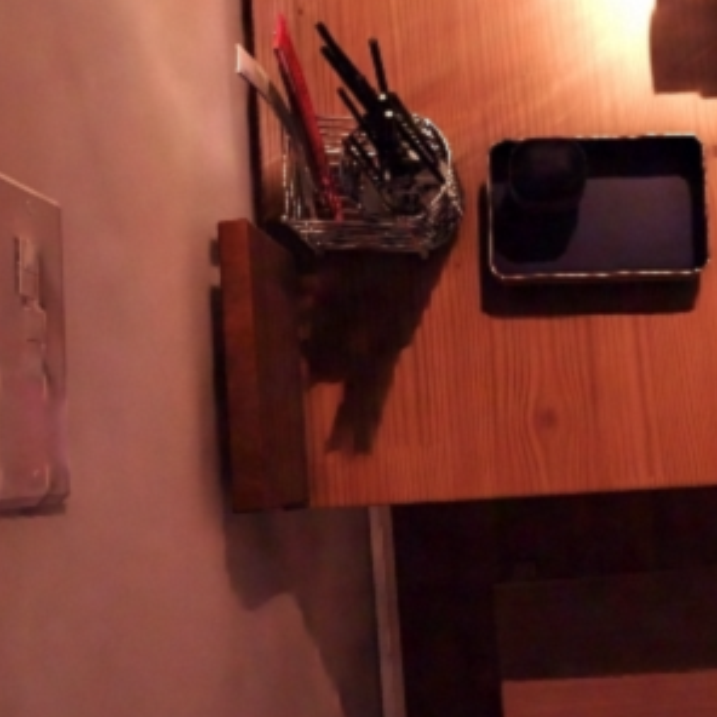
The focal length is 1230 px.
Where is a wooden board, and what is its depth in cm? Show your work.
Position in the image: (274, 437)
Edges: (253, 225), (271, 508)
Span in pixels = sqrt((271 - 253)**2 + (508 - 225)**2) = 284 px
Real span ~ 19.6 cm
Depth = focal length * real span / span in pixels = 1230 * 19.6 / 284 = 84.9 cm
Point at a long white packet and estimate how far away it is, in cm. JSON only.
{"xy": [262, 88], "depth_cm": 82.1}
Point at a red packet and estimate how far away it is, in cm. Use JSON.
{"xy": [311, 129], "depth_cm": 88.3}
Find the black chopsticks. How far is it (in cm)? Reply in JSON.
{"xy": [383, 115], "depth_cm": 78.9}
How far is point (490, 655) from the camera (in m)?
1.673
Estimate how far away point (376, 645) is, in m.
1.562
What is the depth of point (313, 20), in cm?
104.4
